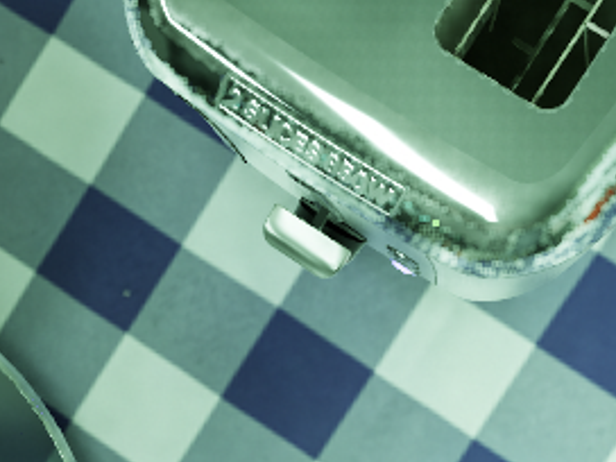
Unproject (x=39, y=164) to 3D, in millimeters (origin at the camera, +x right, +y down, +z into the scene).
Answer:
(-103, -26, 569)

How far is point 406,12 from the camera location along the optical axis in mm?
362

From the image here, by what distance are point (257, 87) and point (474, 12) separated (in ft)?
0.323

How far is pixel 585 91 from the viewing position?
355mm

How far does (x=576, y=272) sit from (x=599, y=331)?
0.074ft

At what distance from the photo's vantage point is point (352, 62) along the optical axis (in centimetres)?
36.4

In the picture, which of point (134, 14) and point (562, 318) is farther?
point (562, 318)

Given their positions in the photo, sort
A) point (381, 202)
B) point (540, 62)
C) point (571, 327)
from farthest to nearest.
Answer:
point (571, 327) → point (540, 62) → point (381, 202)

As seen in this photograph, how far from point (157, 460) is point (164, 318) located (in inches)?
2.14

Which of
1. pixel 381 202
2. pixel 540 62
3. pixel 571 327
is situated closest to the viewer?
pixel 381 202

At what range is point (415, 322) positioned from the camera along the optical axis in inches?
21.57

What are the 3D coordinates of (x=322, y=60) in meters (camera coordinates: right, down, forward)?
(0.004, -0.042, 0.365)

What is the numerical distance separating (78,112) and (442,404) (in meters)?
0.176

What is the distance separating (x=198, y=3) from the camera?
1.213ft

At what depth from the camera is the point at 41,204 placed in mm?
569

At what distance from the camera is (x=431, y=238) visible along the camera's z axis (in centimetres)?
37.2

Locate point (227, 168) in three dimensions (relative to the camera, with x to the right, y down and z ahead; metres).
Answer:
(-0.030, -0.023, 0.558)

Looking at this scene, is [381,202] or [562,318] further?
[562,318]

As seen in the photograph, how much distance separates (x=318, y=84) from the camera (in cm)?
36.5

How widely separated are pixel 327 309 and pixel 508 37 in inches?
5.05

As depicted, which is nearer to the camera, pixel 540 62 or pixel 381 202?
pixel 381 202

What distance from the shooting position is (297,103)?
0.367m

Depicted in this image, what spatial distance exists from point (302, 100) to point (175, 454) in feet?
0.763
